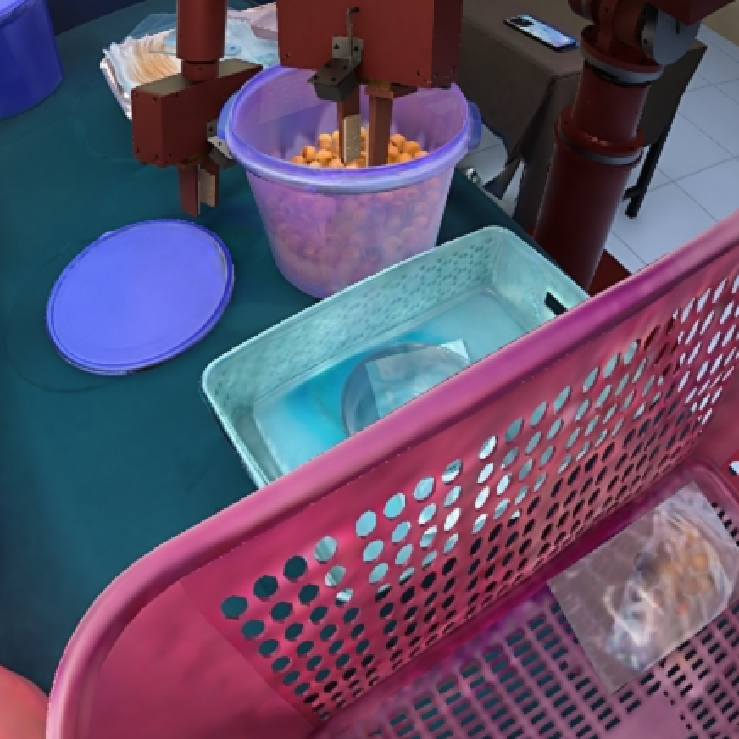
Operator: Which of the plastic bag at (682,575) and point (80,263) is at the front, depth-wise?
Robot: plastic bag at (682,575)
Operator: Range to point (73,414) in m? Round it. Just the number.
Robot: 0.56
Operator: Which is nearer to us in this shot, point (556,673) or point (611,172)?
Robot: point (556,673)
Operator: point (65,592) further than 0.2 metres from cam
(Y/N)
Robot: Y
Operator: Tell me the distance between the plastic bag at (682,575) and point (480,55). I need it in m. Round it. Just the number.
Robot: 1.22
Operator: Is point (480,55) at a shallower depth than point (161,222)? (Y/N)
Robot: N
